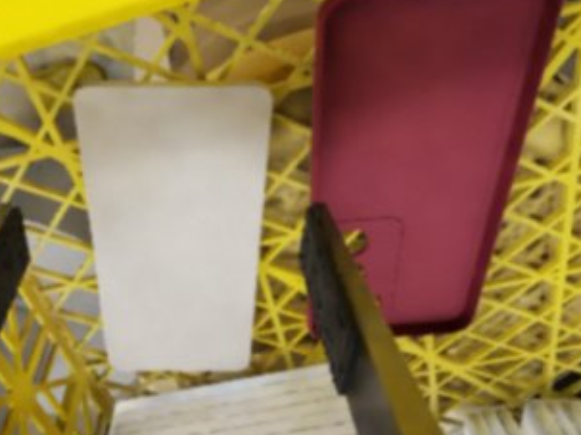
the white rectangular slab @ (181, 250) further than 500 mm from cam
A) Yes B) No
B)
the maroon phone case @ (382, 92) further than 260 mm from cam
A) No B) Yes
A)
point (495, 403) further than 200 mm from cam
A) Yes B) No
A)
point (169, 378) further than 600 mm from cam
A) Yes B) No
B)
